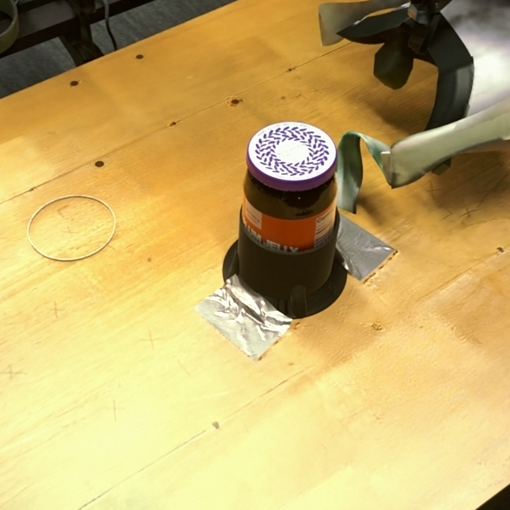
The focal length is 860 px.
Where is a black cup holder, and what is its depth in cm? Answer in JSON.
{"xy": [307, 290], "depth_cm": 68.7}
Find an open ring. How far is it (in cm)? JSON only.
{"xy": [6, 37], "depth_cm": 98.4}
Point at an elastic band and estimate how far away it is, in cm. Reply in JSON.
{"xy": [77, 259], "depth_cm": 74.3}
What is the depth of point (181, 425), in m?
0.629
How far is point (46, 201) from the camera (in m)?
0.796
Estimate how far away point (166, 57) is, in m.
0.940
